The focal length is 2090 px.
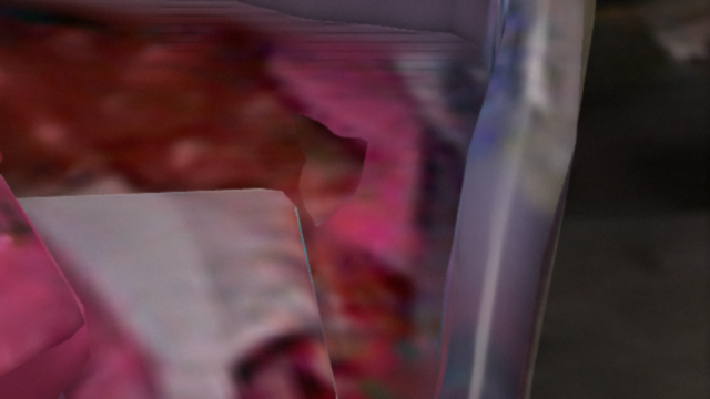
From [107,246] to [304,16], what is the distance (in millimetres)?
103

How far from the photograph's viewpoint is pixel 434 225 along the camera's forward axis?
480 mm

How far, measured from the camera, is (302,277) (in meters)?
0.458

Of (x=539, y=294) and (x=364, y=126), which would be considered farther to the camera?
(x=364, y=126)

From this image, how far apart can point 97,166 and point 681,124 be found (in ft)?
1.727

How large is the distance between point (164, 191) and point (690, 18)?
0.584 m

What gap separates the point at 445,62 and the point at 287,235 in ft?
0.257

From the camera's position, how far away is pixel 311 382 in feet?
1.428

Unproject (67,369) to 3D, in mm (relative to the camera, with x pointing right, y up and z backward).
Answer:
(-59, -35, -429)

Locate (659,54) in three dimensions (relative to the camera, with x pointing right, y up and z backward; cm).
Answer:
(14.6, 7.0, -100.3)

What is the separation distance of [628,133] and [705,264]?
85 mm

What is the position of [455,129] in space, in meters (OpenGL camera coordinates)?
(0.024, 0.017, -0.503)

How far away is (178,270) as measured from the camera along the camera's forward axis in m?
0.451

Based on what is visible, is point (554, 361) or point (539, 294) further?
point (554, 361)

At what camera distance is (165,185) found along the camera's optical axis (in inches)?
19.12

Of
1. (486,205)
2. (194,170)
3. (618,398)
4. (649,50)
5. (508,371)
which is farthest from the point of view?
(649,50)

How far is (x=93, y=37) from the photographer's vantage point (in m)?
0.523

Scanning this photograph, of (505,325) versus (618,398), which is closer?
(505,325)

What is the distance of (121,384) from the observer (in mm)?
429

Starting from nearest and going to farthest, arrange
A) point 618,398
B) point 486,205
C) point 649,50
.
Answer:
point 486,205 → point 618,398 → point 649,50

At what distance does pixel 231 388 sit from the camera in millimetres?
431

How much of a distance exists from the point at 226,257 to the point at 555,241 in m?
0.077

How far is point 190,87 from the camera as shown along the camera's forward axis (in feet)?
1.672
